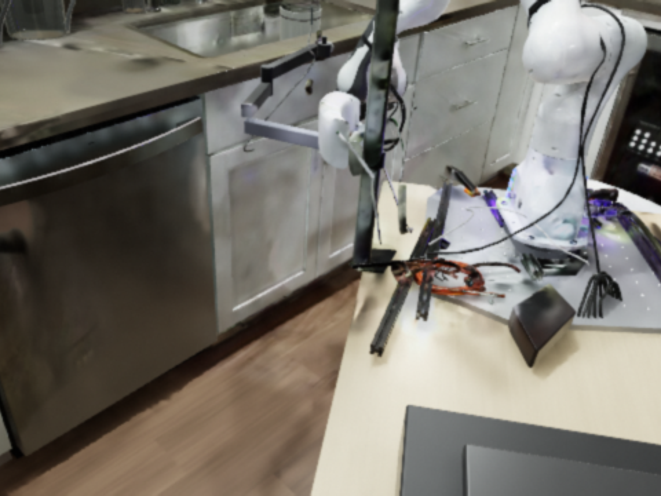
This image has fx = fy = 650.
Operator: Please compare the black block located at (554, 317) and the cabinet door located at (248, 200) and say which is nearer to the camera.
Robot: The black block
Operator: Find the depth of the surface at (406, 349). In m, please. Roughly is fine.
Robot: 1.0 meters
Operator: Do you think the surface at (441, 106) or the surface at (15, 334) is closer to the camera?
Robot: The surface at (15, 334)
Operator: How far is the drawer located at (489, 40) from me, looking through this camera? In m, please. Roughly is fine.
Robot: 2.3 meters
Operator: The surface at (435, 141) farther than the surface at (512, 272) by? In m, please. Roughly is fine.
Robot: 1.2 meters
Operator: how far away is the surface at (77, 273) from the camera in this shot
In m, please. Roughly is fine.
Robot: 1.5 meters
Operator: Less than 0.65 meters between the lens and the surface at (609, 347)?
Robot: No
